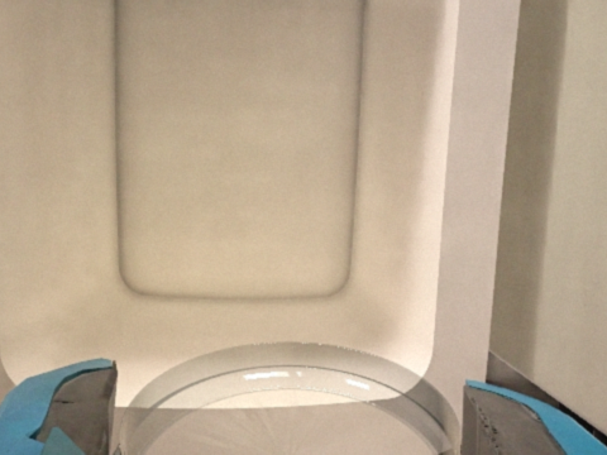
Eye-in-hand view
how far away is the spot at x=71, y=341 from the camera in this shot
Give it in inches.
Answer:
approx. 10.4 in
Where along the depth axis is the spot at x=297, y=300, counting from the camera (inches)?
Answer:
approx. 15.8 in
Estimate depth: the spot at x=455, y=56. Give it in inches.
Answer:
approx. 8.2 in
Compute the depth of the spot at x=320, y=226 in camera coordinates. Give it in inches.
Answer:
approx. 15.7 in
How do the spot at x=116, y=87 and the spot at x=167, y=341 compare, which is closer to the camera?
Answer:
the spot at x=167, y=341
